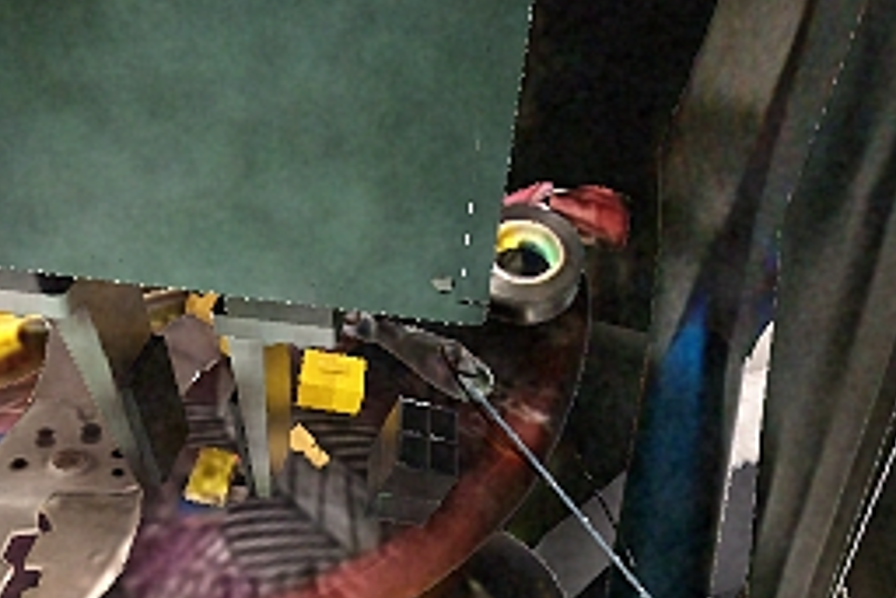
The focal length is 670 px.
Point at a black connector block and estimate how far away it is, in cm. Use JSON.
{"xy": [393, 494], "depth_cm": 21.9}
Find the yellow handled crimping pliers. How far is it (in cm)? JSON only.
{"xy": [82, 449], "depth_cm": 19.9}
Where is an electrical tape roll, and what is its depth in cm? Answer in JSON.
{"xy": [537, 225], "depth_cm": 33.8}
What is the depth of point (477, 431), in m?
0.277
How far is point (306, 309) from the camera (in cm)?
14.9
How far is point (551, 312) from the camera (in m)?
0.326
